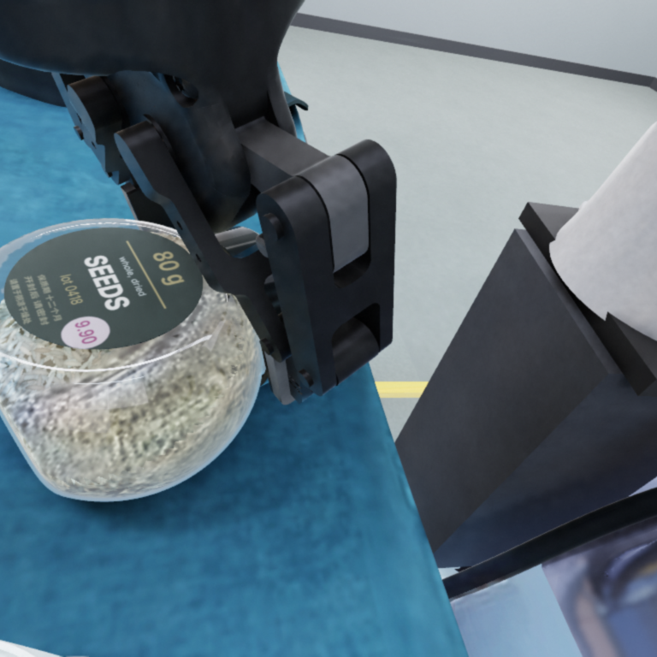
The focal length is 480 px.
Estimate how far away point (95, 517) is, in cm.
16.0
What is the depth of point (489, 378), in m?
0.386
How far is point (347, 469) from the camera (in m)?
0.192
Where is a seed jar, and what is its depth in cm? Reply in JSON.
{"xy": [56, 317], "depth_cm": 13.0}
